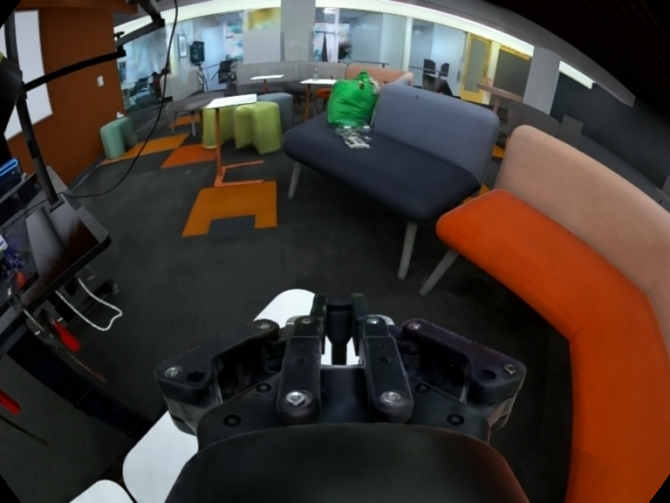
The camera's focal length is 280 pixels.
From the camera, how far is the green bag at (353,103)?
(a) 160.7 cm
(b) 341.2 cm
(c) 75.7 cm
(a) 160.7 cm
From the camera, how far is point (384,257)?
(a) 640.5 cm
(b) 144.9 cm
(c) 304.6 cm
(b) 144.9 cm
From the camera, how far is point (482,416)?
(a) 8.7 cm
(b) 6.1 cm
(b) 6.1 cm
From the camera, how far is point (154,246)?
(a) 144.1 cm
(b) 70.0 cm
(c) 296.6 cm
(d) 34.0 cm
(a) 144.1 cm
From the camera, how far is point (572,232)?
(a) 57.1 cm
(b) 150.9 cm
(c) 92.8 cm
(c) 92.8 cm
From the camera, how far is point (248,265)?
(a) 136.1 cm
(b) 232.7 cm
(a) 136.1 cm
